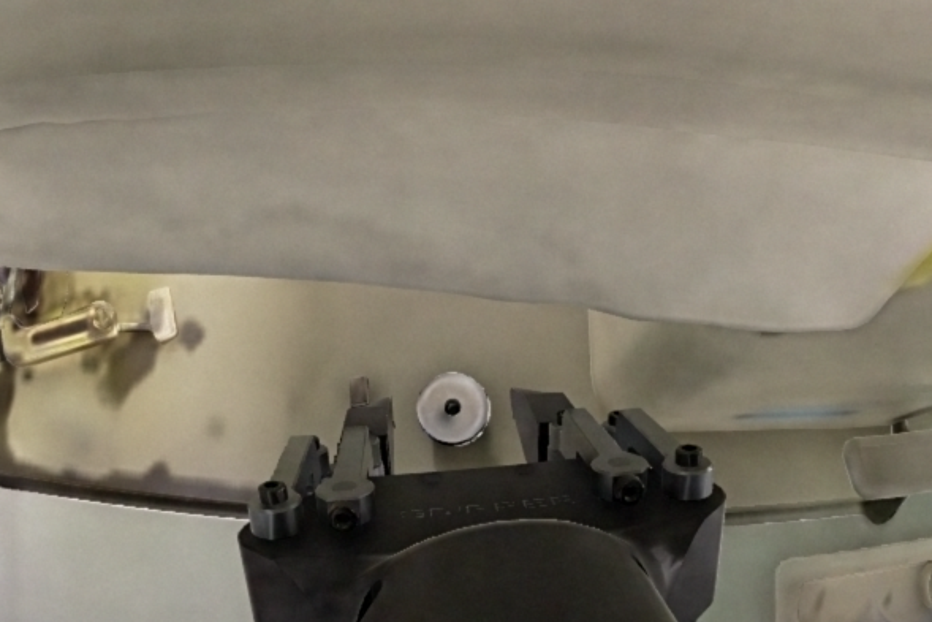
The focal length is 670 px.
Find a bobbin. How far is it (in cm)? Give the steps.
Location: (466, 393)
Edge pixels: (453, 371), (453, 446)
Apparent size = 446 - 371 = 75 px
Real size ≈ 2.7 cm
Depth = focal length · real size / apparent size = 670 · 2.7 / 75 = 24.1 cm
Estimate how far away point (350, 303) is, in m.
0.273
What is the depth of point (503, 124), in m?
0.072
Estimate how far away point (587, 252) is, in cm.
9.9
